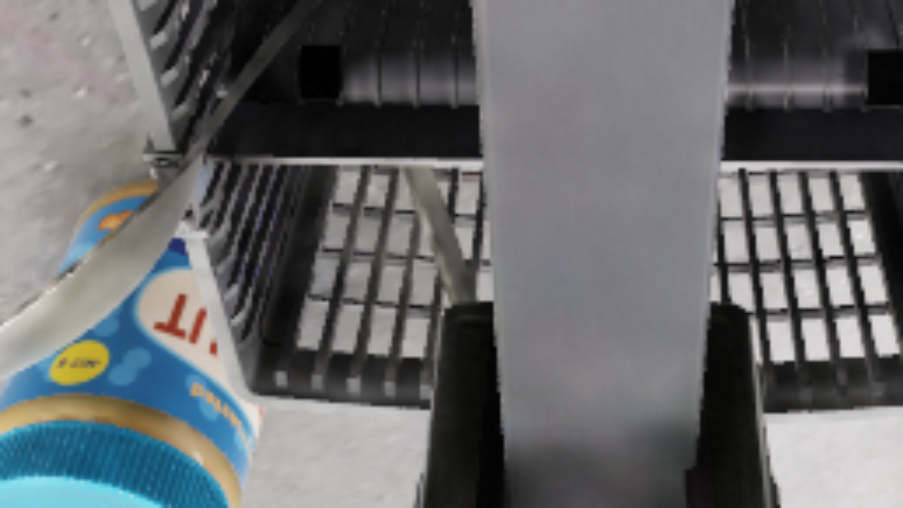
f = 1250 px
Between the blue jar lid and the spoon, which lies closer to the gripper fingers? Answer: The spoon.
